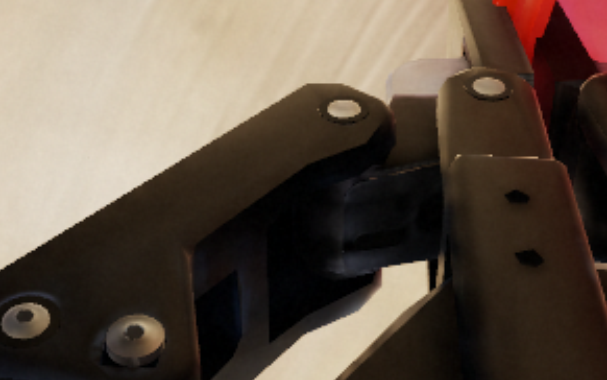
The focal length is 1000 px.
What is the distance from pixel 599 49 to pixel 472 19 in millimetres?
104

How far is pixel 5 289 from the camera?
3.56 inches

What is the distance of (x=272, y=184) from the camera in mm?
106

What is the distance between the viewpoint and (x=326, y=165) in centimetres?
11.2

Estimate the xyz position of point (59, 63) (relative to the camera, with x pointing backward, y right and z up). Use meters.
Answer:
(-0.224, -0.055, 0.029)

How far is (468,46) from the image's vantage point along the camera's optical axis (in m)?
0.14

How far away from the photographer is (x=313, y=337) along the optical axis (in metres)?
0.28

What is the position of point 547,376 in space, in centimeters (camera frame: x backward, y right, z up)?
(-7.7, 1.8, -1.4)

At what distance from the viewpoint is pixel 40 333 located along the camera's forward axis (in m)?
0.09

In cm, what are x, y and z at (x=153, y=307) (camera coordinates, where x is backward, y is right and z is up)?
(-8.9, -1.3, -1.0)

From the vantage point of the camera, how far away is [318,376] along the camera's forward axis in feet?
0.95

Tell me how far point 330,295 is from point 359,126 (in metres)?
0.02

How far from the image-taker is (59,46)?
222 mm

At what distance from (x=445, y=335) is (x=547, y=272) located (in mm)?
11

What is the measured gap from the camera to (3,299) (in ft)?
0.29
